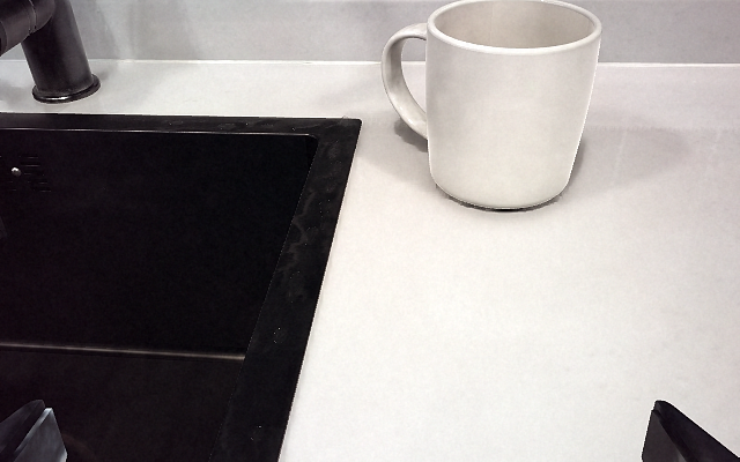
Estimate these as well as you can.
Query: Find the difference in distance from the camera, the spot at <291, 153> versus the spot at <439, 404>. Round it.
Result: 19 cm.
Query: Do you think the spot at <701, 283> or the spot at <119, 347> is closer to the camera?
Result: The spot at <701, 283>.
Query: Which is closer to where the photo was taken from, the white mug at pixel <476, 75> or the spot at <258, 226>?
Result: The white mug at pixel <476, 75>.
Query: How much further from the lens than the spot at <330, 337> is the spot at <523, 36>? Round it.
Result: 9 cm.
